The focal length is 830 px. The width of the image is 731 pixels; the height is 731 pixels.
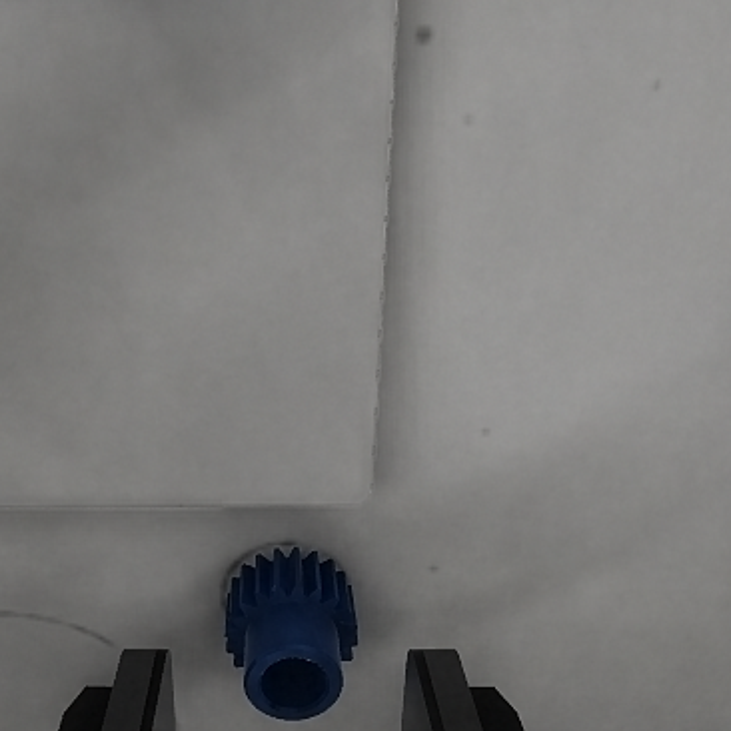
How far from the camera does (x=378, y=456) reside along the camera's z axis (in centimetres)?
13.8

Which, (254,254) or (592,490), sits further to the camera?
(592,490)

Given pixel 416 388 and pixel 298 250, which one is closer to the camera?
pixel 298 250

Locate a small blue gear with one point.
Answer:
[298,666]

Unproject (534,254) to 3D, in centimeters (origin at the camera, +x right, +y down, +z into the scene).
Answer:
(2.5, -1.6, 12.7)

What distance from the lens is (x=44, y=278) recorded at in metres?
0.106

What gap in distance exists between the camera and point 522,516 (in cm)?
14.6

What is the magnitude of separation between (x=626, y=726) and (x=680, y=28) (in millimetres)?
126

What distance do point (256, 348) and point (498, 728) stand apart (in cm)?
6.2

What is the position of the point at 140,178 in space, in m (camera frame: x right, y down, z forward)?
(-0.028, -0.024, 0.103)

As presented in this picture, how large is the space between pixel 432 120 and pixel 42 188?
2.11 inches

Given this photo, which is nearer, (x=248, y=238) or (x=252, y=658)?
(x=248, y=238)

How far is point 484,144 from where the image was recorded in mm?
120

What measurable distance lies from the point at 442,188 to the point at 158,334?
0.149 ft

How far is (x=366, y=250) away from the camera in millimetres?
110

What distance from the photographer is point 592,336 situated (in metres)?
0.134

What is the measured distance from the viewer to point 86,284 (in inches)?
4.22

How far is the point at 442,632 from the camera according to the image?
6.06 inches
